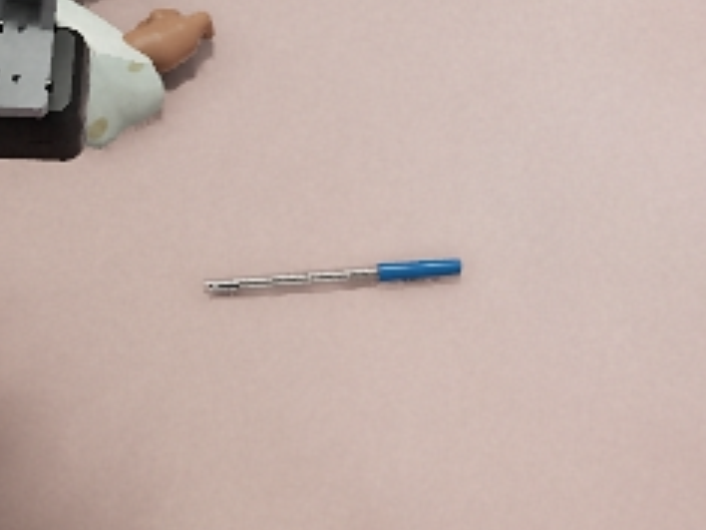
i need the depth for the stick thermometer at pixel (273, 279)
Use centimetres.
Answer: Approx. 71.4 centimetres
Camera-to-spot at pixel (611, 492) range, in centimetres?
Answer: Approx. 67.1 centimetres
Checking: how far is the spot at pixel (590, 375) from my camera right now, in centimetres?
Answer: Approx. 70.2 centimetres
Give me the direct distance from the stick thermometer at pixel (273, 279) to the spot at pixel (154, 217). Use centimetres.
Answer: Approx. 7.3 centimetres
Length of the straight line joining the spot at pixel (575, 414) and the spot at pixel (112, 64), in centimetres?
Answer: Approx. 28.8 centimetres
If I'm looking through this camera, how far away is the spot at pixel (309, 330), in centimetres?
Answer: Approx. 71.0 centimetres
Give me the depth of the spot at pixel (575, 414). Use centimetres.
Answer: Approx. 69.1 centimetres
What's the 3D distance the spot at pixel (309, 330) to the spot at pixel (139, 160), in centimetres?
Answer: Approx. 13.1 centimetres
